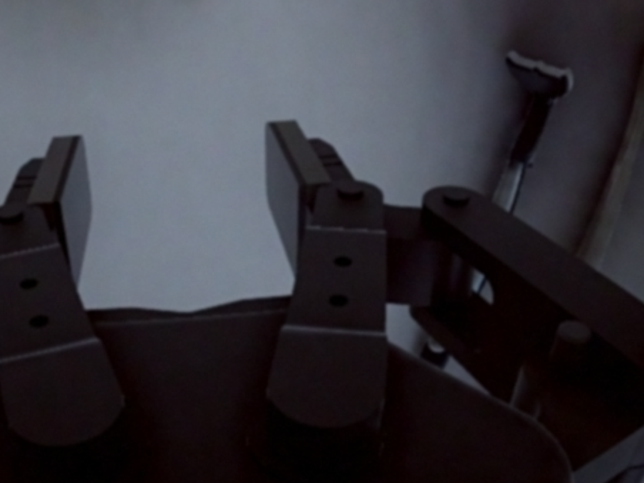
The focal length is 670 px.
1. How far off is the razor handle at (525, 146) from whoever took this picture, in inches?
9.0 in
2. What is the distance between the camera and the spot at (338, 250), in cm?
9.5 cm
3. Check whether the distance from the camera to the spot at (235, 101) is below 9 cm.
No
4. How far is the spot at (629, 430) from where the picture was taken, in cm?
8.2 cm
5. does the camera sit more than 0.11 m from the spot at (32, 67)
Yes
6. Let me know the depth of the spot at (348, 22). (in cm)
21.2 cm
